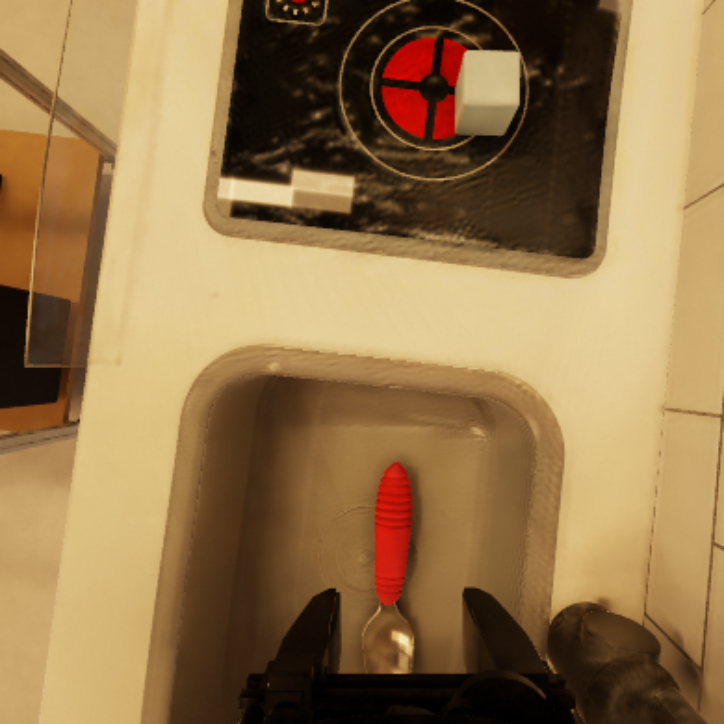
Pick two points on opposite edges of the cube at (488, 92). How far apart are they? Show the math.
True size ≈ 2.9 cm
Edge pixels: (454, 92), (519, 92)
Size in the image = 519 - 454 = 65 px
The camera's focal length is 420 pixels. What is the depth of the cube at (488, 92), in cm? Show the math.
Depth = focal length * true size / size in the image = 420 * 2.9 / 65 = 18.7 cm
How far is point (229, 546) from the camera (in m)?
0.238
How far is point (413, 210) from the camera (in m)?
0.199
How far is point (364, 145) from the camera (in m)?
0.199
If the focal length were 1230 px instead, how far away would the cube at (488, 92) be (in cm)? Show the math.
Depth = focal length * true size / size in the image = 1230 * 2.9 / 65 = 54.9 cm
